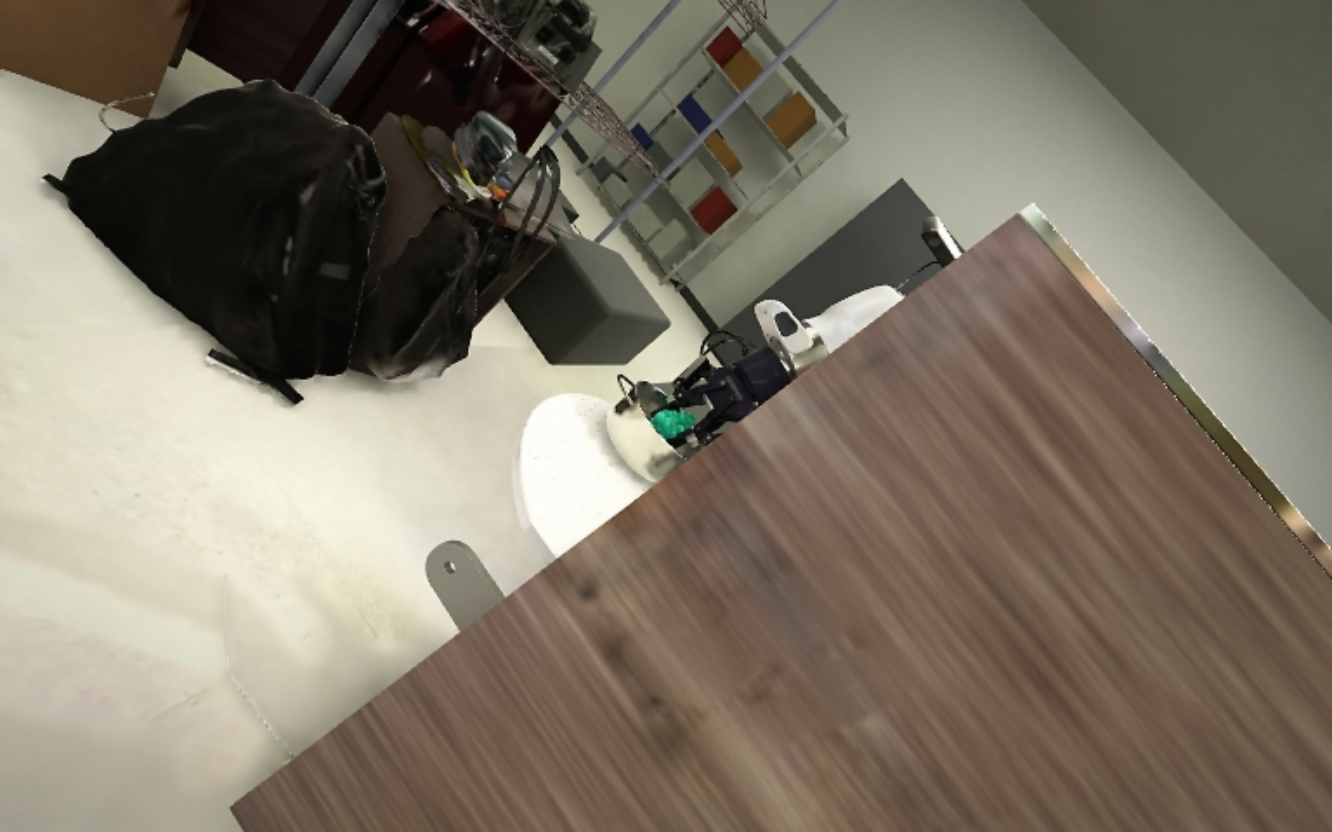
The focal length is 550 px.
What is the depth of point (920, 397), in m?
0.358
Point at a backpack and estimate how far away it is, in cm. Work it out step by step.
Location: (224, 196)
Edge pixels: (159, 297), (351, 124)
Span in pixels = √((351 − 159)² + (297 − 124)²) = 258 px
Actual span ≈ 45.3 cm
Depth = focal length × actual span ÷ span in pixels = 550 × 45.3 ÷ 258 = 96.6 cm
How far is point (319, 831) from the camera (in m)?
0.598
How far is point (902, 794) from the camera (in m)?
0.394
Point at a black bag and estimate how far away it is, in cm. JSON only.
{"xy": [408, 333], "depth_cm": 111.9}
